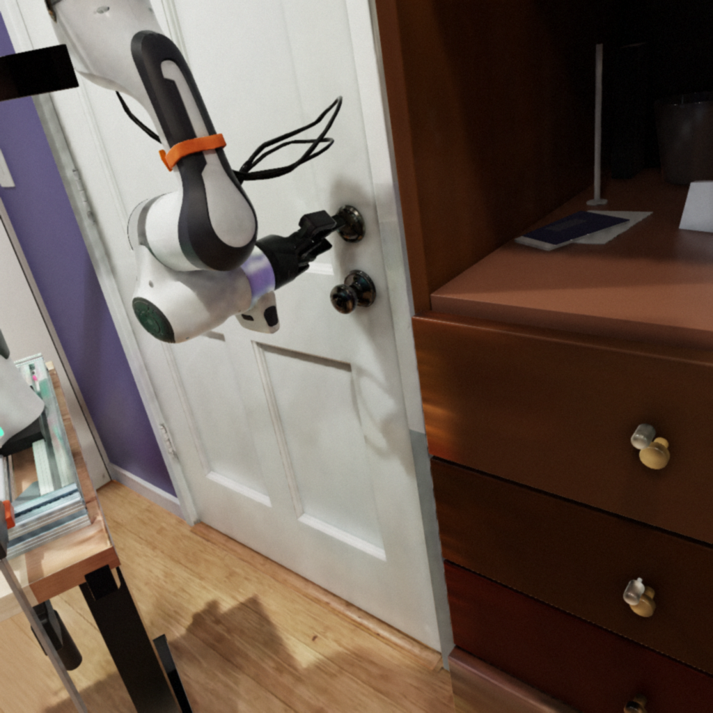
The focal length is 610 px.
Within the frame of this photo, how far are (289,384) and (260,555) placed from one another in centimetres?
69.7

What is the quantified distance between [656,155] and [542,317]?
0.39 meters

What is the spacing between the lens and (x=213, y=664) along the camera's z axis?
1.50m

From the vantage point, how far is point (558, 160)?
571mm

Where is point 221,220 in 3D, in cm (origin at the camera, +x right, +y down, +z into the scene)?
(-14.8, -14.9, 67.1)

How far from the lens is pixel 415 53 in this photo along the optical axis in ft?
1.25

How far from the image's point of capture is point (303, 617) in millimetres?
1583

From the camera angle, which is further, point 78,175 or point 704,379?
point 78,175

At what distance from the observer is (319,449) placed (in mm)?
1388

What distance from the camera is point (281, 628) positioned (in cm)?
156.4

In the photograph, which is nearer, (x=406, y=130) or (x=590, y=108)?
(x=406, y=130)

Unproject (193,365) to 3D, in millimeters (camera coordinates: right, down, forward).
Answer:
(-422, 22, 1588)

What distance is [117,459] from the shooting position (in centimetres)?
219.9

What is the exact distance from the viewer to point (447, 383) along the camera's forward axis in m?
0.45

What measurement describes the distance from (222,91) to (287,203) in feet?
0.73

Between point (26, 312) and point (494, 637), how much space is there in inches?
73.79

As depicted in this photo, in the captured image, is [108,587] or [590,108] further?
[108,587]
